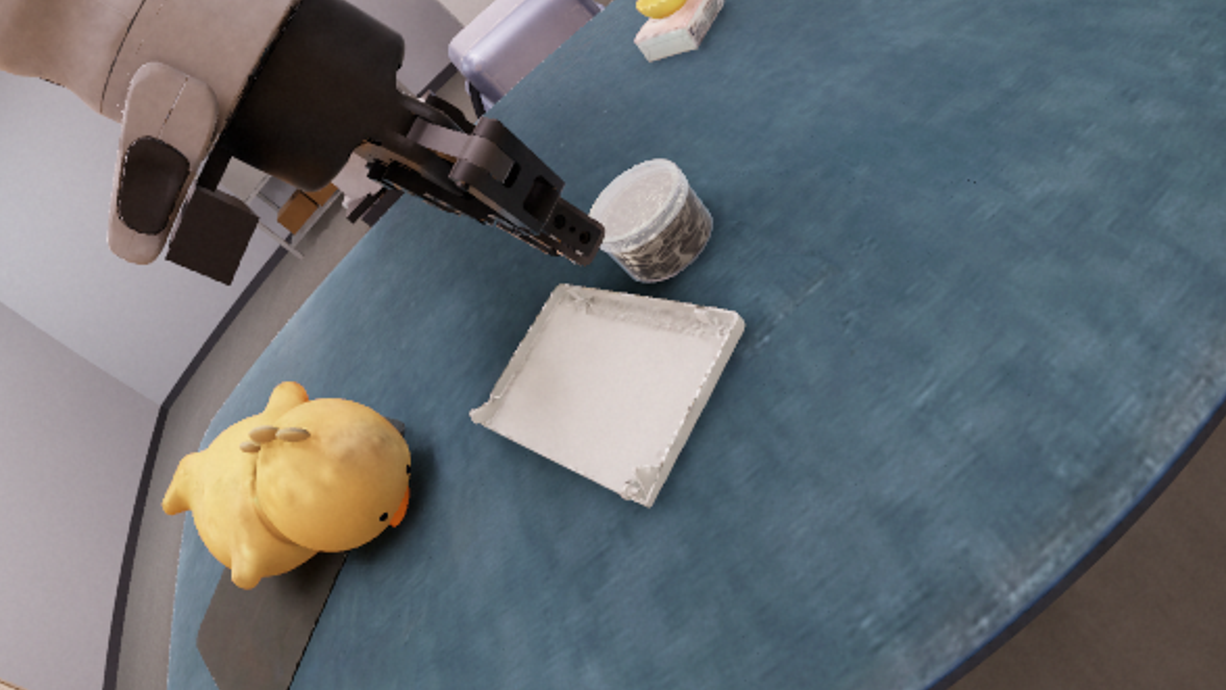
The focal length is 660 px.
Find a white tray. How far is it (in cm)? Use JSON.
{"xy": [609, 405], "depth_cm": 32.6}
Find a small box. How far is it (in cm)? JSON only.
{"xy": [678, 28], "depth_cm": 46.6}
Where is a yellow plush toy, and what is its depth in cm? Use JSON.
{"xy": [303, 505], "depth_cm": 33.7}
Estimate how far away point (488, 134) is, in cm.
21.3
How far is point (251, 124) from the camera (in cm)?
19.5
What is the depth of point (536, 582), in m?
0.299
